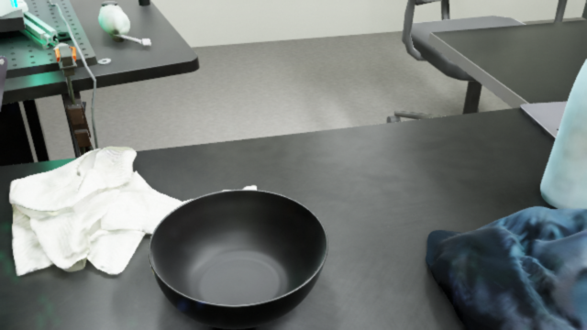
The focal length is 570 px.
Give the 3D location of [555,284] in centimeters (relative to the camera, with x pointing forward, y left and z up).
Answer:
(47.6, -21.7, -9.9)

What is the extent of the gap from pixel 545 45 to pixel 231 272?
3.038ft

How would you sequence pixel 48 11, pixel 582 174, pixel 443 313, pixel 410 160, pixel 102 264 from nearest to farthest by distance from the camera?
pixel 443 313 < pixel 102 264 < pixel 582 174 < pixel 410 160 < pixel 48 11

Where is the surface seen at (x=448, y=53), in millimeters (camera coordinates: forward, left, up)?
(1199, -324, 233)

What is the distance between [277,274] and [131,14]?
68.9cm

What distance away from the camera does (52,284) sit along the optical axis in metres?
0.587

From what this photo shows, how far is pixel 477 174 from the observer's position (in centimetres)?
77.4

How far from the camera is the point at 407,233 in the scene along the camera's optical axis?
2.182 ft

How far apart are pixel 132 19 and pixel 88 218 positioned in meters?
0.540

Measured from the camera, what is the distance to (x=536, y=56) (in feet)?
3.782

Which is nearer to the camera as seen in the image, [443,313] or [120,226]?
[443,313]

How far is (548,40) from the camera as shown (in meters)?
1.233

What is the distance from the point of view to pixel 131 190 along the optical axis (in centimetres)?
70.5

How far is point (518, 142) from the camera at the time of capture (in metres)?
0.851

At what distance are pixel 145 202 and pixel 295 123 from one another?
1.803m

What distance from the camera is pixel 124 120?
246.7cm

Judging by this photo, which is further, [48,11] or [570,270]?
[48,11]
